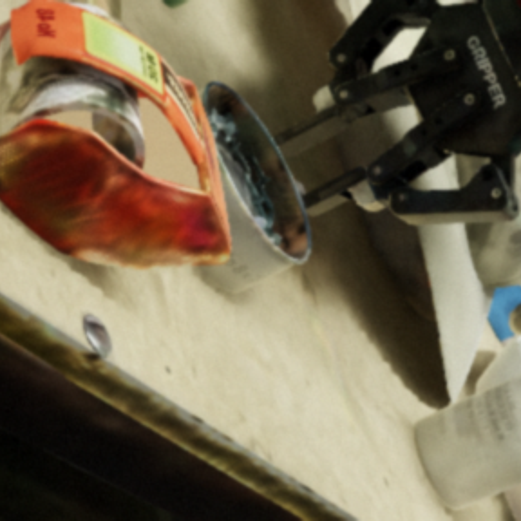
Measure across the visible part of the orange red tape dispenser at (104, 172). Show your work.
Actual span ~ 8.5 cm
Opposite edges: (104, 10), (104, 263)
Apparent span = 263 - 10 = 253 px
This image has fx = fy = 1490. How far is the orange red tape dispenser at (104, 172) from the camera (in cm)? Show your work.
Depth = focal length * actual span / apparent span = 1490 * 8.5 / 253 = 50.1 cm
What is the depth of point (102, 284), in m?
0.524
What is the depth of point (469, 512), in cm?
81.2
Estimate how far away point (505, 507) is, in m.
0.887
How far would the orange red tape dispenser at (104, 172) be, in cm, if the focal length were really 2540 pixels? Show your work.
Depth = focal length * actual span / apparent span = 2540 * 8.5 / 253 = 85.3 cm
